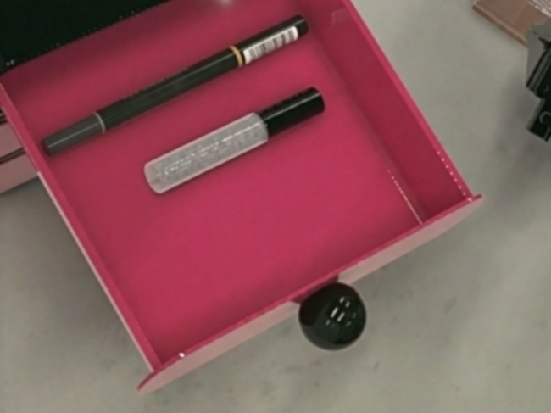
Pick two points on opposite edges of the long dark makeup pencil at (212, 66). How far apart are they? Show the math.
Physical size ≈ 14.3 cm
Endpoints: (42, 149), (306, 21)
Size in pixels = √((306 − 42)² + (149 − 21)²) = 293 px
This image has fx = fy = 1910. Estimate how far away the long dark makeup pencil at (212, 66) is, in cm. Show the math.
Depth = focal length × physical size / size in pixels = 1910 × 14.3 / 293 = 93.2 cm
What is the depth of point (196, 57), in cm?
90.5
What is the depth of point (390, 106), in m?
0.903
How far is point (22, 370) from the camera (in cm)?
95.0
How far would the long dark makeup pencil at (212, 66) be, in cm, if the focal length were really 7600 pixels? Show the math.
Depth = focal length × physical size / size in pixels = 7600 × 14.3 / 293 = 370.9 cm
